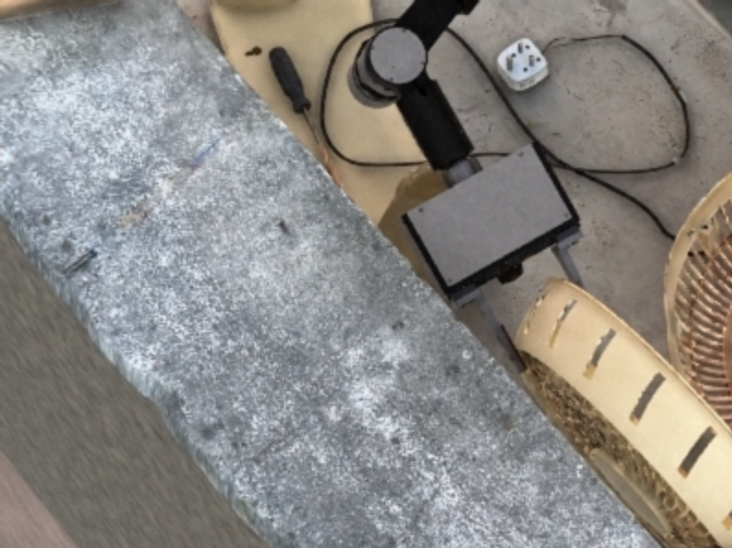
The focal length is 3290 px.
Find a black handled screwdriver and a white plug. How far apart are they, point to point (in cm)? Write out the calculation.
Black handled screwdriver: pixel (295, 89), depth ≈ 336.1 cm
White plug: pixel (524, 65), depth ≈ 339.3 cm
Gap in the image plane ≈ 23.4 cm
Depth gap = 339.3 - 336.1 = 3.2 cm
Straight-line distance = √(gap in the image plane² + depth gap²) = √(23.4² + 3.2²) = 23.6 cm
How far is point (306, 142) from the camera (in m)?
3.35
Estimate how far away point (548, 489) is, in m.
2.78
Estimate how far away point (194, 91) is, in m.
2.96
